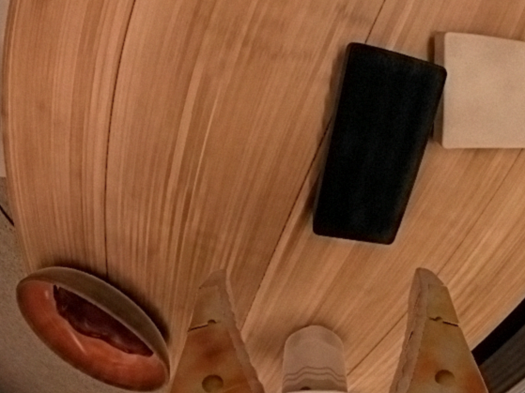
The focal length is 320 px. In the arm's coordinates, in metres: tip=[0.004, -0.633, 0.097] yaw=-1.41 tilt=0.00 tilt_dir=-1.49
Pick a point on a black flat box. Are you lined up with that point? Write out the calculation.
Black flat box: at (371, 182)
Spot straight below the gripper: (318, 210)
Gap right in the picture: about 0.034 m
Gap up in the picture: about 0.021 m
Picture right, in the arm's axes = (cos(yaw), sin(yaw)) = (cos(-1.41), sin(-1.41)) = (0.160, -0.987)
Picture up, in the arm's axes = (-sin(yaw), cos(yaw)) = (0.987, 0.160)
Move = gap right * picture right + gap up * picture up = 0.034 * (0.160, -0.987) + 0.021 * (0.987, 0.160) = (0.026, -0.030) m
Target = tip + move = (0.004, -0.633) + (0.026, -0.030) = (0.030, -0.663) m
Distance to move = sqrt(0.026^2 + (-0.030)^2) = 0.040 m
Lined up (within 0.02 m)? 0.040 >= 0.02, so no
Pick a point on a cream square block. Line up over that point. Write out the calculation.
Cream square block: at (504, 75)
Spot straight below the gripper: (318, 210)
Gap right in the picture: about 0.122 m
Gap up in the picture: about 0.098 m
Picture right, in the arm's axes = (cos(yaw), sin(yaw)) = (cos(-1.41), sin(-1.41)) = (0.160, -0.987)
Picture up, in the arm's axes = (-sin(yaw), cos(yaw)) = (0.987, 0.160)
Move = gap right * picture right + gap up * picture up = 0.122 * (0.160, -0.987) + 0.098 * (0.987, 0.160) = (0.116, -0.105) m
Target = tip + move = (0.004, -0.633) + (0.116, -0.105) = (0.120, -0.738) m
Distance to move = sqrt(0.116^2 + (-0.105)^2) = 0.156 m
Lined up to begin with (within 0.02 m)? 0.156 >= 0.02, so no
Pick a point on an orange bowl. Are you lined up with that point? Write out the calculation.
Orange bowl: at (80, 349)
Spot straight below the gripper: (318, 210)
Gap right in the picture: about -0.320 m
Gap up in the picture: about -0.222 m
Picture right, in the arm's axes = (cos(yaw), sin(yaw)) = (cos(-1.41), sin(-1.41)) = (0.160, -0.987)
Picture up, in the arm's axes = (-sin(yaw), cos(yaw)) = (0.987, 0.160)
Move = gap right * picture right + gap up * picture up = -0.320 * (0.160, -0.987) + (-0.222) * (0.987, 0.160) = (-0.270, 0.280) m
Target = tip + move = (0.004, -0.633) + (-0.270, 0.280) = (-0.266, -0.353) m
Distance to move = sqrt((-0.270)^2 + 0.280^2) = 0.389 m
Lined up (within 0.02 m)? 0.389 >= 0.02, so no
